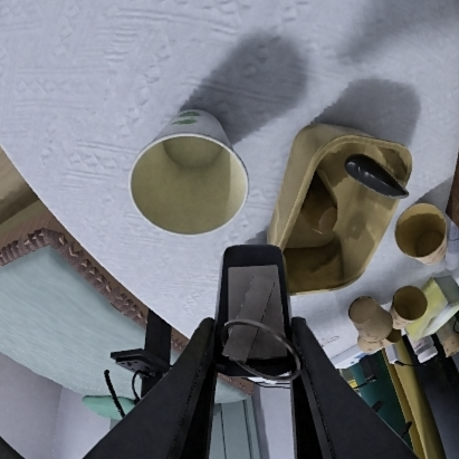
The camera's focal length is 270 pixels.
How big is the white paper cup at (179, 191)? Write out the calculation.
Actual size ≈ 7.2 cm
Opposite edges: (148, 223), (230, 141)
Size in the image = √((230 − 148)² + (223 − 141)²) = 116 px
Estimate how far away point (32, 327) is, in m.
0.92
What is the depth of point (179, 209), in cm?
18.6
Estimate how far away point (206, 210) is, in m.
0.19
